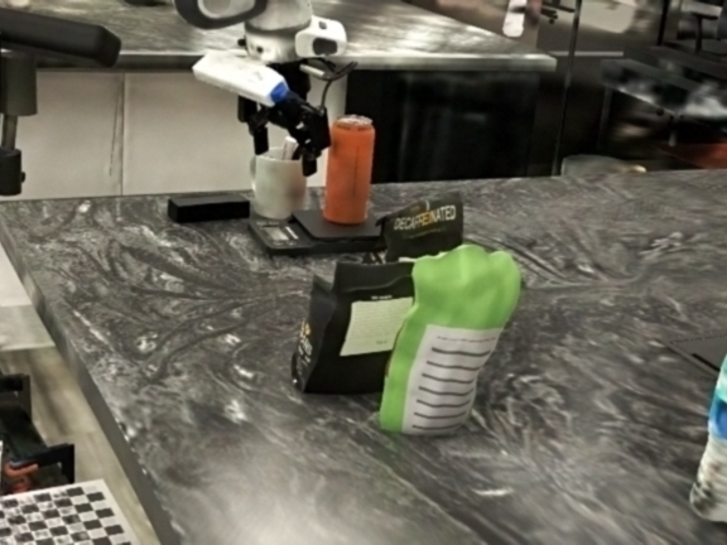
<question>I'm trying to tell which is farther from the camera, the orange drink can located at <355, 178> or the plastic water bottle located at <716, 495>.</question>
<answer>the orange drink can</answer>
<question>How far does the black oblong block located at <235, 201> lie from the point of view of this shot? [metres]</question>
<answer>about 1.87m</answer>
<question>Which of the green bag located at <478, 304> and the surface at <335, 27> is at the front, depth-wise?</question>
<answer>the green bag located at <478, 304></answer>
<question>Guess how far the surface at <345, 308> is from the lens. [metres]</question>
<answer>about 1.23m</answer>
<question>From where this photo was taken, how far away is the surface at <492, 321>? [metres]</question>
<answer>about 1.22m</answer>
